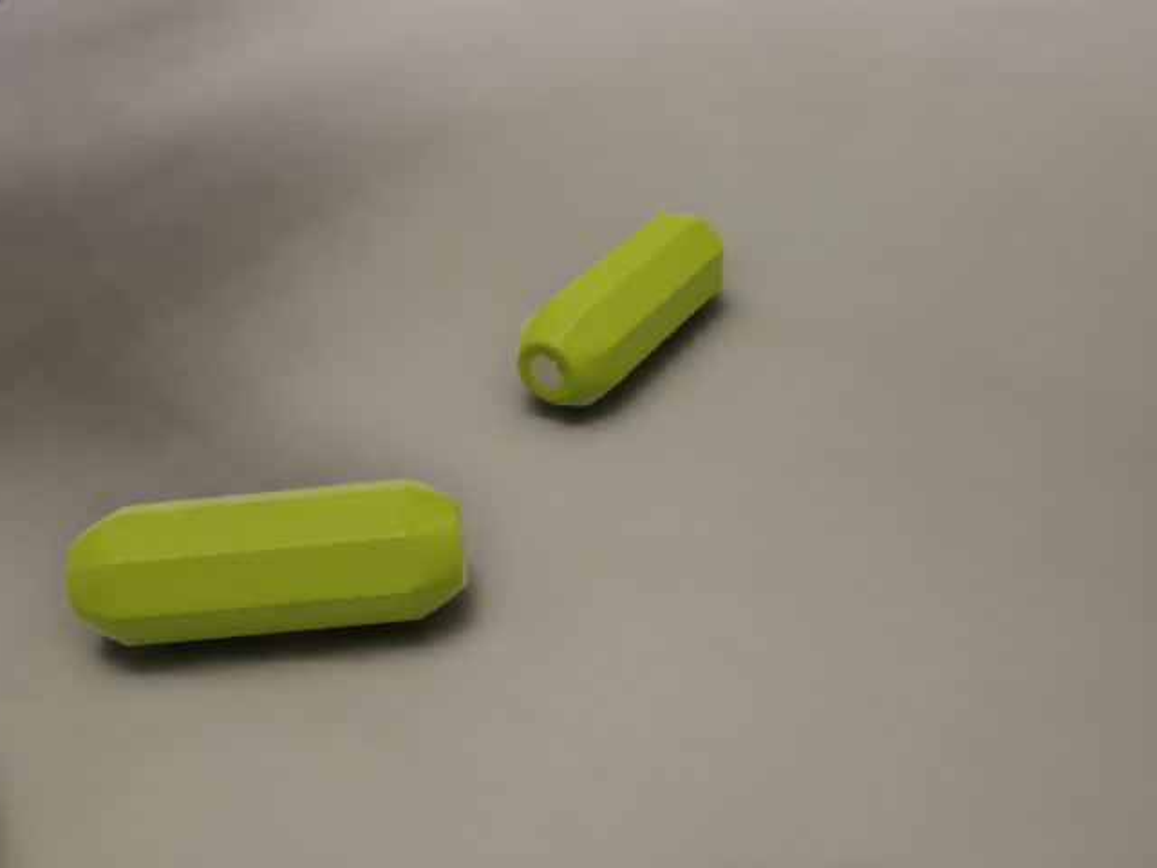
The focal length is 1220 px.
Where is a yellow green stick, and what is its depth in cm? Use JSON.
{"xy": [232, 557], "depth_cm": 15.1}
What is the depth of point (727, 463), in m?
0.183
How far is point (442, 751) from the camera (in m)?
0.142
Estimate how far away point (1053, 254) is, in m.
0.226
